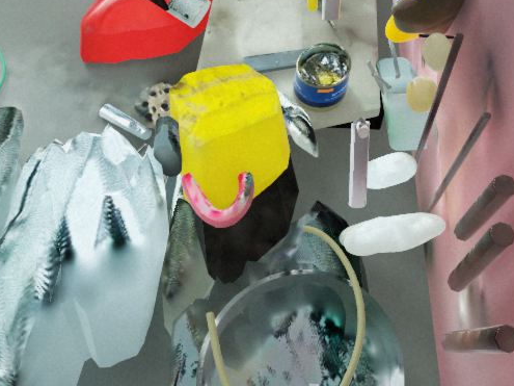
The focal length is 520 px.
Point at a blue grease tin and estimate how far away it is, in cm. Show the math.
Position in the image: (329, 70)
Edge pixels: (316, 112), (327, 42)
Size in pixels = sqrt((327 - 316)^2 + (112 - 42)^2) = 71 px
Physical size ≈ 12.4 cm
Distance = focal length * physical size / size in pixels = 520 * 12.4 / 71 = 90.8 cm
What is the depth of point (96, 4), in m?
1.18
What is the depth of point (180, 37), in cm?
116.4
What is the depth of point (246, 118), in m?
0.83
